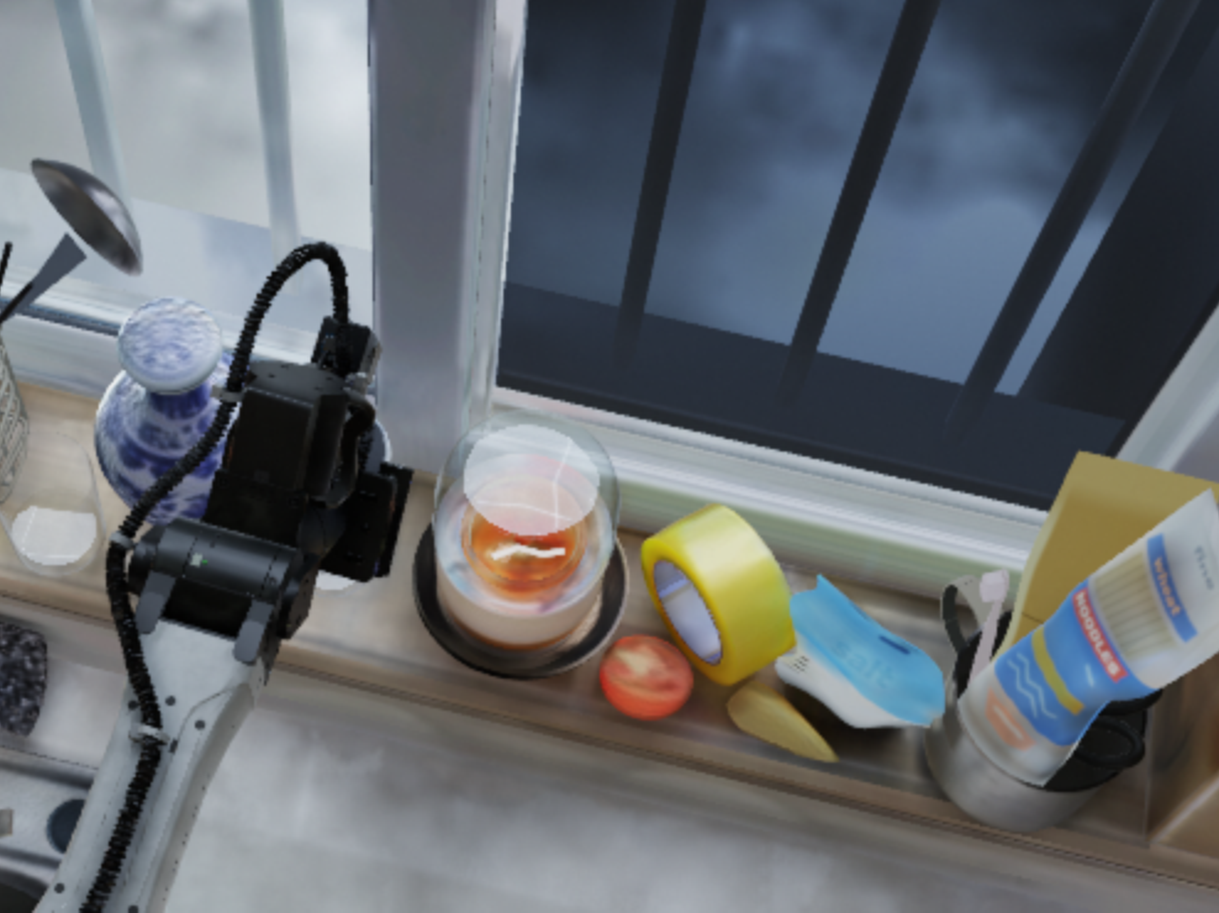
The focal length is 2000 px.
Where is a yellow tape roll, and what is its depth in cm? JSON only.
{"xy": [716, 568], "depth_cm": 129.6}
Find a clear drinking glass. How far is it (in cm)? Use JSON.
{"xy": [65, 529], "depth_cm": 132.7}
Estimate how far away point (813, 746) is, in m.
1.350
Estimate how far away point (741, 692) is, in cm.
136.8
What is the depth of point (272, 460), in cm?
103.4
